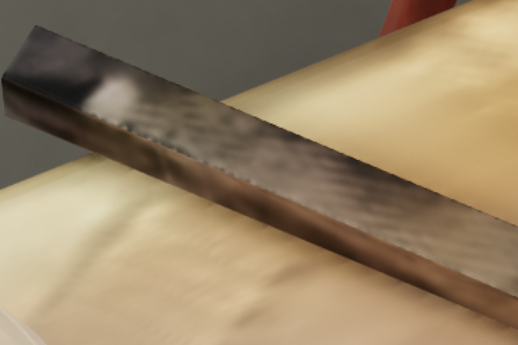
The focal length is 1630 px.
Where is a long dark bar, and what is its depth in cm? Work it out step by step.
Pixel: (164, 139)
Endpoints: (462, 307), (498, 219)
Span in the image = √((498 - 462)² + (307 - 219)²) = 95 px
True span ≈ 1.9 cm
Depth = focal length × true span / span in the image = 1630 × 1.9 / 95 = 32.6 cm
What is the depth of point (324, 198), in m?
0.331
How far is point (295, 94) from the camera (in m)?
0.363
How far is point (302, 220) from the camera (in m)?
0.334
